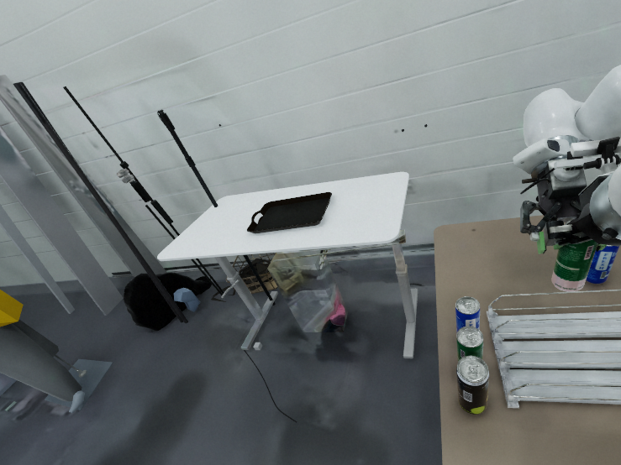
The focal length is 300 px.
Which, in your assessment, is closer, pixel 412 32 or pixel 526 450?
pixel 526 450

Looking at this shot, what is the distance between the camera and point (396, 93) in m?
1.80

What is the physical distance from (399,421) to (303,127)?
1834mm

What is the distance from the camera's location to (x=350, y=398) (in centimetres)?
156.8

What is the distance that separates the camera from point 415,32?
1.61 metres

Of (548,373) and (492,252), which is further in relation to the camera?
(492,252)

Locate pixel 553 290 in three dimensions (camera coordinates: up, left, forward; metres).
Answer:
(-0.155, -0.650, 0.708)

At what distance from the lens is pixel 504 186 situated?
1.89m

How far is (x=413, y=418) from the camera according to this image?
4.471ft

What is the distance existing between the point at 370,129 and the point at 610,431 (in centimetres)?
182.5

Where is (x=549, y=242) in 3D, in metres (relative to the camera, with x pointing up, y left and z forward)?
(-0.017, -0.380, 0.429)

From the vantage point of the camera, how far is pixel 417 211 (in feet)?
7.17

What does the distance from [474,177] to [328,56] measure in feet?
3.80

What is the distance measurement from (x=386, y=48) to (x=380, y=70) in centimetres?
10.8

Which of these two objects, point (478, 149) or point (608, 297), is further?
point (478, 149)

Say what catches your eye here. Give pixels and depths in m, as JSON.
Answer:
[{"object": "black can", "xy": [470, 371], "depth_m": 0.500}, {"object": "black serving tray", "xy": [311, 211], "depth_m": 1.529}]

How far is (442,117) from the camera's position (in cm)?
179.0

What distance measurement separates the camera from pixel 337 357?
1.81 m
